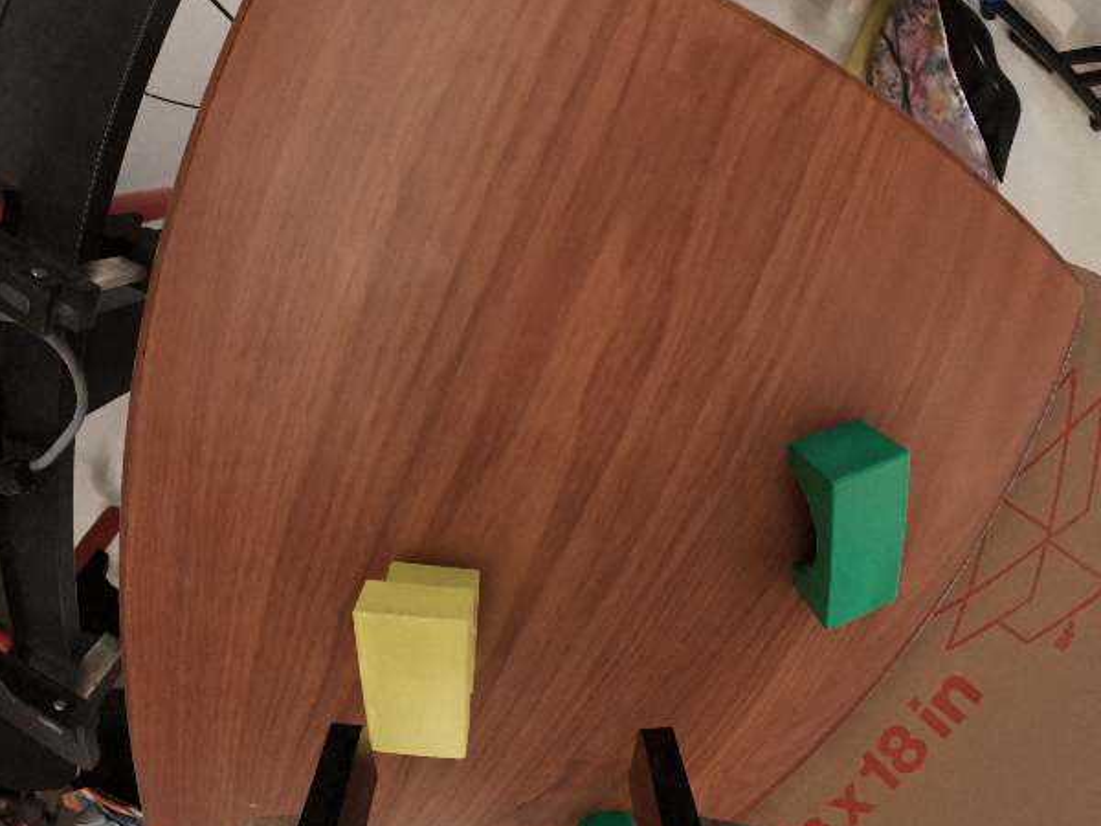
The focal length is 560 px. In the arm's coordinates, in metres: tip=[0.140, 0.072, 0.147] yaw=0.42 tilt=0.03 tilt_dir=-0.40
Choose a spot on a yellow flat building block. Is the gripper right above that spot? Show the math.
Yellow flat building block: at (408, 658)
Going straight down, the gripper lands at: (500, 570)
Error right in the picture: about -0.024 m
Error up in the picture: about 0.004 m
Picture right, in the arm's axes = (cos(yaw), sin(yaw)) = (cos(0.42), sin(0.42)) = (0.913, 0.408)
Picture up, in the arm's axes = (-sin(yaw), cos(yaw)) = (-0.408, 0.913)
Move = error right * picture right + error up * picture up = -0.024 * (0.913, 0.408) + 0.004 * (-0.408, 0.913) = (-0.024, -0.006) m
Goal = tip + move = (0.140, 0.072) + (-0.024, -0.006) = (0.116, 0.066) m
Distance to move = sqrt((-0.024)^2 + (-0.006)^2) = 0.025 m
Lined up (within 0.02 m)? 0.025 >= 0.02, so no
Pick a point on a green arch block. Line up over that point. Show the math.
Green arch block: at (859, 483)
Going straight down, the gripper lands at: (500, 570)
Error right in the picture: about 0.100 m
Error up in the picture: about 0.042 m
Picture right, in the arm's axes = (cos(yaw), sin(yaw)) = (cos(0.42), sin(0.42)) = (0.913, 0.408)
Picture up, in the arm's axes = (-sin(yaw), cos(yaw)) = (-0.408, 0.913)
Move = error right * picture right + error up * picture up = 0.100 * (0.913, 0.408) + 0.042 * (-0.408, 0.913) = (0.074, 0.079) m
Goal = tip + move = (0.140, 0.072) + (0.074, 0.079) = (0.214, 0.151) m
Distance to move = sqrt(0.074^2 + 0.079^2) = 0.108 m
Lined up before the move (within 0.02 m)? 0.108 >= 0.02, so no
